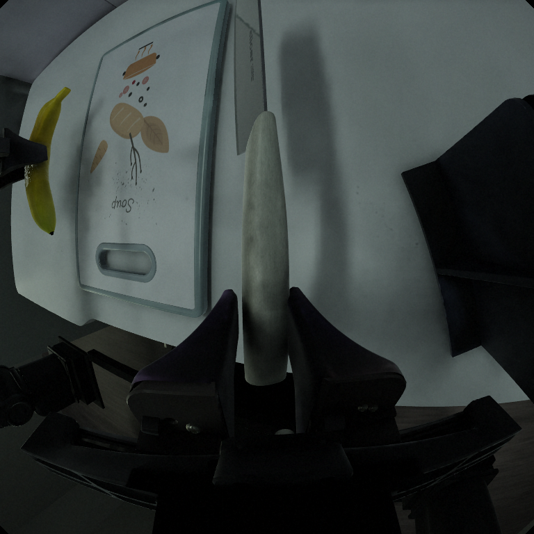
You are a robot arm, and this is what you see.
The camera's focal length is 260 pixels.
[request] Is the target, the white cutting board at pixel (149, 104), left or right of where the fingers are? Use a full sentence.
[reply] To bring the tool in line with the white cutting board at pixel (149, 104), nudge it left.
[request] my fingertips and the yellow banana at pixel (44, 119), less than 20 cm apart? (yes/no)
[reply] No
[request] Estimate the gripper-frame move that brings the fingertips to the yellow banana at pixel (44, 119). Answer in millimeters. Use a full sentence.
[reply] The hand-frame displacement from the fingertips to the yellow banana at pixel (44, 119) is 279 mm left, 151 mm up and 170 mm forward.
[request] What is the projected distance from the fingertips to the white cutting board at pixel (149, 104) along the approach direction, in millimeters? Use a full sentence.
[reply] For the fingertips to be even with the white cutting board at pixel (149, 104), the arm must advance 178 mm.
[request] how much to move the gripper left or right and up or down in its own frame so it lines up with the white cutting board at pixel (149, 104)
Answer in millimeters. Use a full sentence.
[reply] In the end effector's frame, pointing the fingers straight at the white cutting board at pixel (149, 104) calls for a shift of 122 mm left and 132 mm up.
